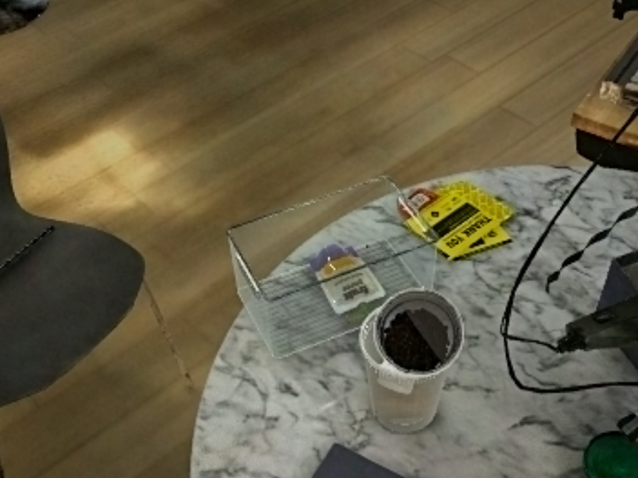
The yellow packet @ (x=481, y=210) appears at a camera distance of 4.8 feet.
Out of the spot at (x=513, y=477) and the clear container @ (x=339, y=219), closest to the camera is the spot at (x=513, y=477).
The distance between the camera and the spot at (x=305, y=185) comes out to 8.6 feet.
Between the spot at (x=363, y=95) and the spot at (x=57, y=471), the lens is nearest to the spot at (x=57, y=471).
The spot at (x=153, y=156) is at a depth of 9.0 feet.
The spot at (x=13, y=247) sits 6.2 feet from the camera.
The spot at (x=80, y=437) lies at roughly 6.7 feet from the camera.
